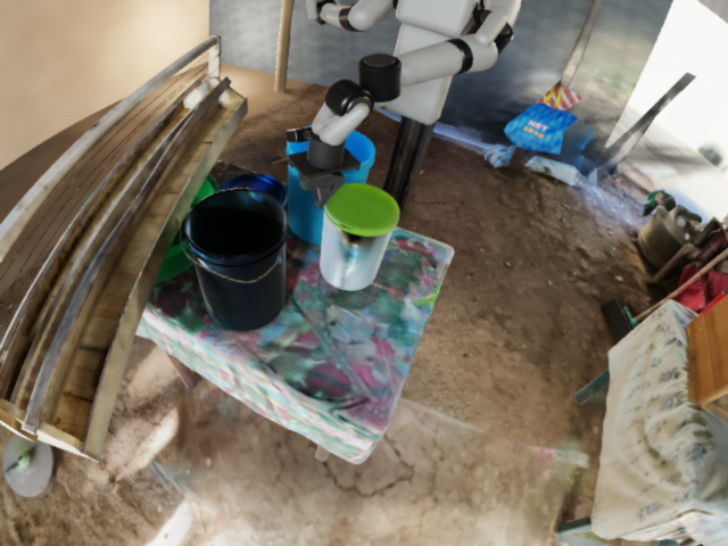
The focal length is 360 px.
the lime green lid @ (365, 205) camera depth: 63.3 centimetres
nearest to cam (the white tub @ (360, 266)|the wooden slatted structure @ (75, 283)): the wooden slatted structure
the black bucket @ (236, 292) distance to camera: 53.8 centimetres
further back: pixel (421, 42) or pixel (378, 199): pixel (421, 42)
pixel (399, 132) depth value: 115.8 centimetres
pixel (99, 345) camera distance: 42.9 centimetres
